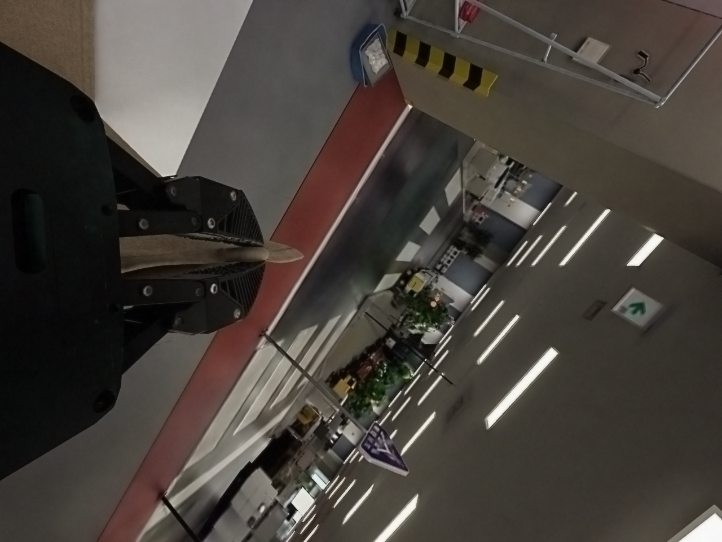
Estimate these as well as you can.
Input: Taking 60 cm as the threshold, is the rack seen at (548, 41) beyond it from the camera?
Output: yes
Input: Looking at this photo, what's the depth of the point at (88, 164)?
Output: 6.6 cm
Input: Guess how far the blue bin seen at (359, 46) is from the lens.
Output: 169.9 cm
